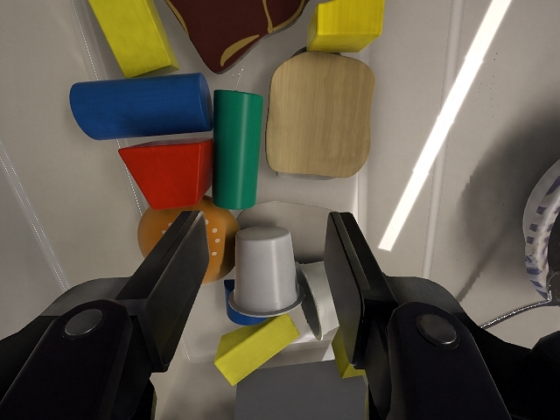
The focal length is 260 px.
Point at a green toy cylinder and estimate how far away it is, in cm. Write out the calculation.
Position in the image: (231, 151)
Endpoints: (236, 209), (238, 92)
Span in pixels = sqrt((238 - 236)^2 + (209 - 92)^2) = 117 px
True span: about 6.2 cm
Depth = focal length * true span / span in pixels = 260 * 6.2 / 117 = 13.8 cm
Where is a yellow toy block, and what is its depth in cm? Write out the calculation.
Position in the image: (251, 344)
Endpoints: (217, 368), (288, 315)
Span in pixels = sqrt((288 - 217)^2 + (368 - 315)^2) = 89 px
True span: about 6.6 cm
Depth = focal length * true span / span in pixels = 260 * 6.6 / 89 = 19.3 cm
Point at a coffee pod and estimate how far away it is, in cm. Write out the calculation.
Position in the image: (272, 259)
Endpoints: (266, 225), (266, 317)
Span in pixels = 317 - 225 = 92 px
True span: about 5.6 cm
Depth = focal length * true span / span in pixels = 260 * 5.6 / 92 = 15.8 cm
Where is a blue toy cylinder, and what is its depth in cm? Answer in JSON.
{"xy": [181, 98], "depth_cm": 12.4}
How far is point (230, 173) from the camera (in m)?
0.140
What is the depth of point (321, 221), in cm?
18.1
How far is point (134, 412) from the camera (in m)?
0.047
